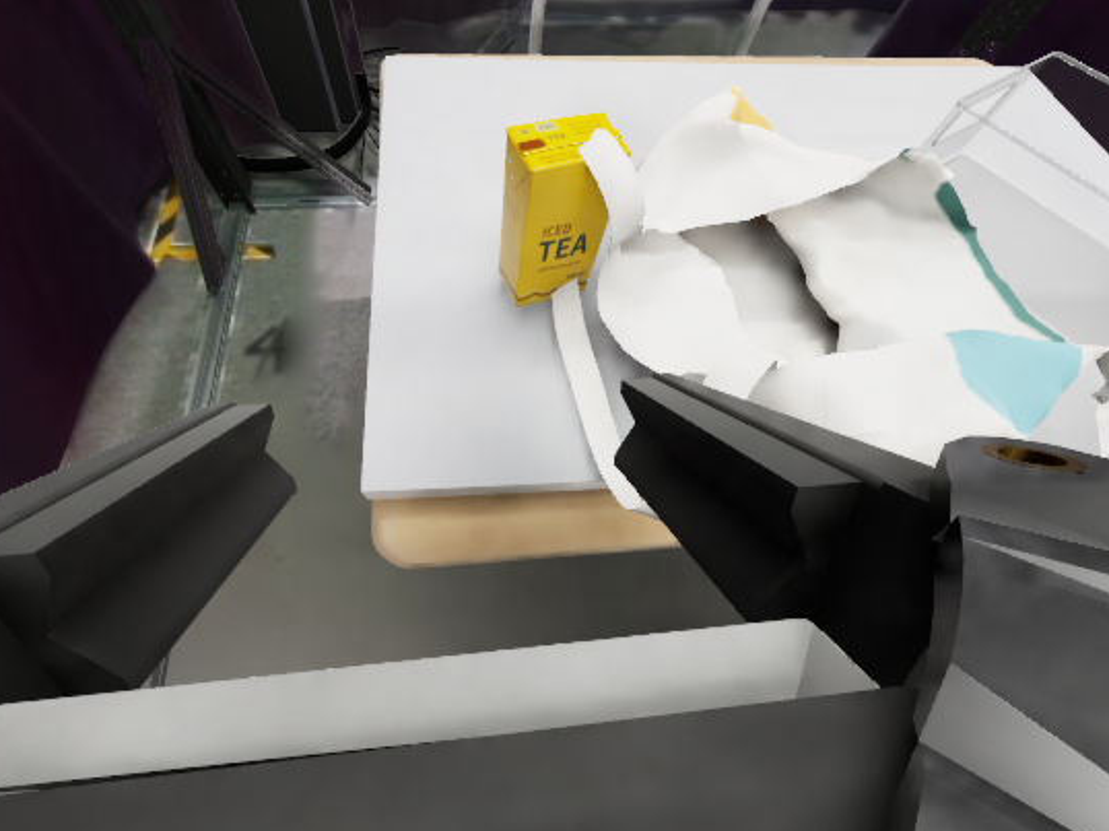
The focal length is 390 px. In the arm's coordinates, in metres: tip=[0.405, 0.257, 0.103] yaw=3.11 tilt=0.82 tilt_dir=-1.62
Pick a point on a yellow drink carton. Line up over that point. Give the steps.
Yellow drink carton: pixel (545, 178)
Spot straight below the gripper: (470, 544)
Offset right in the picture ≈ 0.058 m
Offset up in the picture ≈ 0.181 m
Picture right, in the arm's axes = (cos(yaw), sin(yaw)) = (cos(3.11), sin(3.11)) = (-1.000, 0.032)
Picture up, in the arm's axes = (-sin(yaw), cos(yaw)) = (-0.032, -1.000)
Move = offset right × picture right + offset up × picture up = 0.058 × (-1.000, 0.032) + 0.181 × (-0.032, -1.000) = (-0.064, -0.179) m
Target = tip + move = (0.405, 0.257) + (-0.064, -0.179) = (0.341, 0.078) m
Length of the move = √((-0.064)² + (-0.179)²) = 0.190 m
Lined up before moving (within 0.02 m)? 0.190 ≥ 0.02, so no
